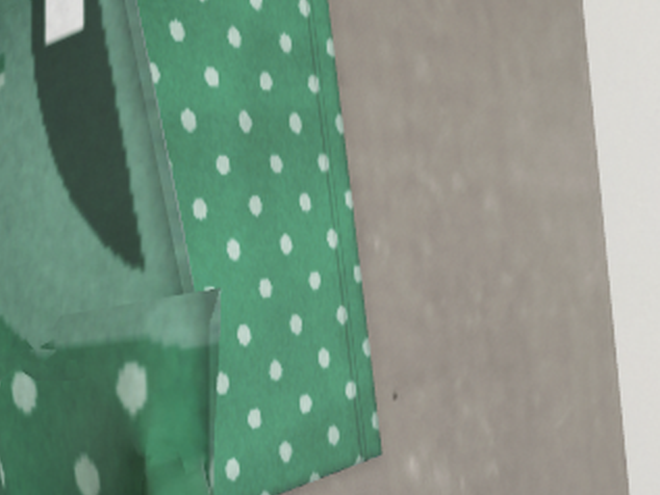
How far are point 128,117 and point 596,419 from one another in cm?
58.8

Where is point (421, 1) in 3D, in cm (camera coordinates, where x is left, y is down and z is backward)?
(-4.8, -13.3, -60.6)

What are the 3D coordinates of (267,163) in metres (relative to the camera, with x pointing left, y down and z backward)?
(0.028, -0.037, -0.473)

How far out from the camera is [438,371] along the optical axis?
0.582m

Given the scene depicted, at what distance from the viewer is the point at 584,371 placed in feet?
2.404

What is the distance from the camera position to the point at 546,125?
72.0 centimetres

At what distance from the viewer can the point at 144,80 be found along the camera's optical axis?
21.5cm

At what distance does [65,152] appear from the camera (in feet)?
0.734

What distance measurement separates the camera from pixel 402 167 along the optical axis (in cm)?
57.3

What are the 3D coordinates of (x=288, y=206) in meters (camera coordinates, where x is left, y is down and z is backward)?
(0.019, -0.018, -0.482)

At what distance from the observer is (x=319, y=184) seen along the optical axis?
0.503 metres

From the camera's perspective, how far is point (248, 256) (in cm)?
45.6

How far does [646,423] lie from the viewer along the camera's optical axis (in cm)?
77.3

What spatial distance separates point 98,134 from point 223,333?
0.227m
